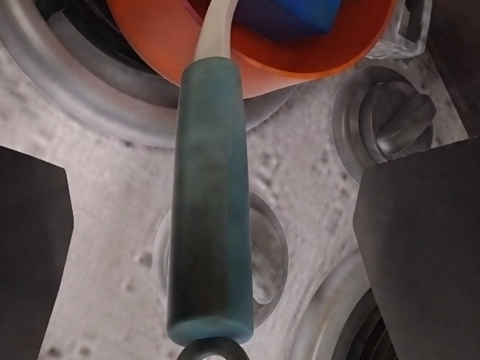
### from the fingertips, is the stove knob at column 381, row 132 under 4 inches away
no

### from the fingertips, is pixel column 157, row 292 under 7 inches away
yes

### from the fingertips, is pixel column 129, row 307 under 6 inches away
yes

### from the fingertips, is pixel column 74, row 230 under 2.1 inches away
no

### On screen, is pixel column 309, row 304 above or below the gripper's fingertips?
below

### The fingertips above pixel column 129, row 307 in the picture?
yes

